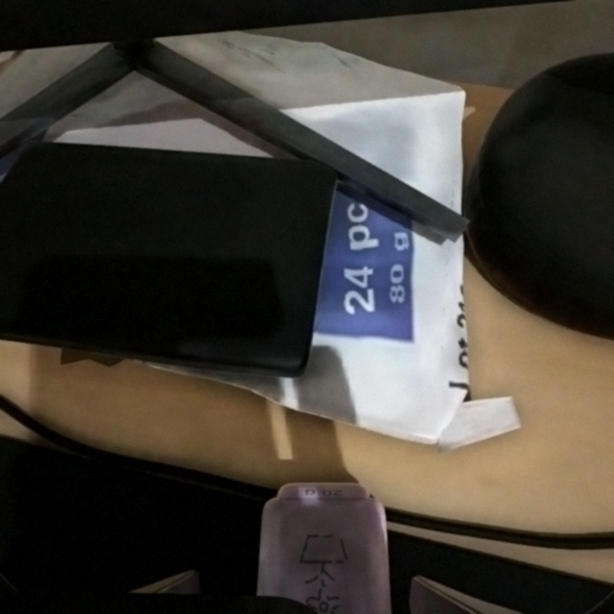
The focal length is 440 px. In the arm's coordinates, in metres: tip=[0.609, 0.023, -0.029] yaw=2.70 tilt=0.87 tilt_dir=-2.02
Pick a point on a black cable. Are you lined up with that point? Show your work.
Black cable: pixel (163, 468)
Where the gripper would land if it went straight down: (304, 585)
Gap right in the image ≈ -0.062 m
Gap up in the image ≈ 0.042 m
Image right, in the arm's axes = (cos(yaw), sin(yaw)) = (cos(2.70), sin(2.70)) = (-0.904, 0.427)
Image up, in the arm's axes = (-sin(yaw), cos(yaw)) = (-0.427, -0.904)
Move = gap right · image right + gap up · image up = -0.062 · (-0.904, 0.427) + 0.042 · (-0.427, -0.904) = (0.038, -0.064) m
Goal = tip + move = (0.609, 0.023) + (0.038, -0.064) = (0.647, -0.041) m
Length of the move = √(0.038² + (-0.064)²) = 0.074 m
Lined up (within 0.02 m)? 0.074 ≥ 0.02, so no
